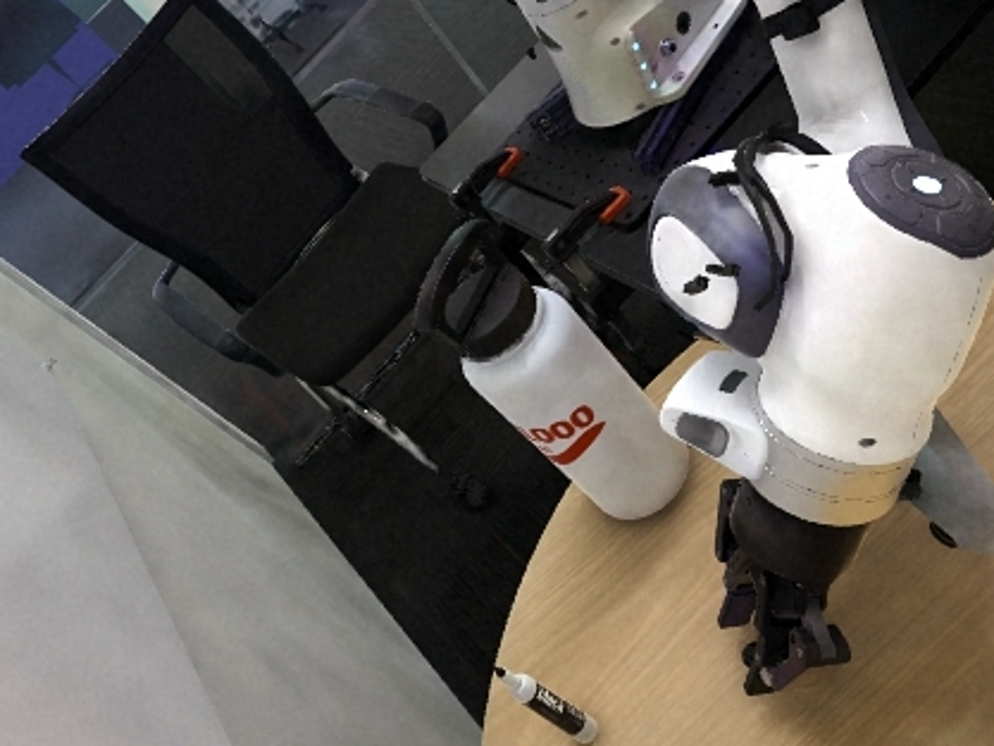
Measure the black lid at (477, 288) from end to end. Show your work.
True size ≈ 7.5 cm
Opposite edges: (431, 264), (531, 317)
Size in pixels = √((531 − 431)² + (317 − 264)²) = 113 px
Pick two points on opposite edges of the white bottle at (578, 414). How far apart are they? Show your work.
True size ≈ 8.5 cm
Opposite edges: (541, 450), (624, 372)
Size in pixels = √((624 − 541)² + (450 − 372)²) = 114 px
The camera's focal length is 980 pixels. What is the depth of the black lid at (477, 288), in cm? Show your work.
Depth = focal length × true size ÷ size in pixels = 980 × 7.5 ÷ 113 = 65.0 cm
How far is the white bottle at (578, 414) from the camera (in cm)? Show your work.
Depth = focal length × true size ÷ size in pixels = 980 × 8.5 ÷ 114 = 73.1 cm
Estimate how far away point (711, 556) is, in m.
0.733
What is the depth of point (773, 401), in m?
0.493
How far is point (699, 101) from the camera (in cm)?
104.2
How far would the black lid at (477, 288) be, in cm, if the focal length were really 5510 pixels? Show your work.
Depth = focal length × true size ÷ size in pixels = 5510 × 7.5 ÷ 113 = 365.7 cm
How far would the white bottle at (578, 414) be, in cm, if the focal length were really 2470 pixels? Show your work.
Depth = focal length × true size ÷ size in pixels = 2470 × 8.5 ÷ 114 = 184.2 cm
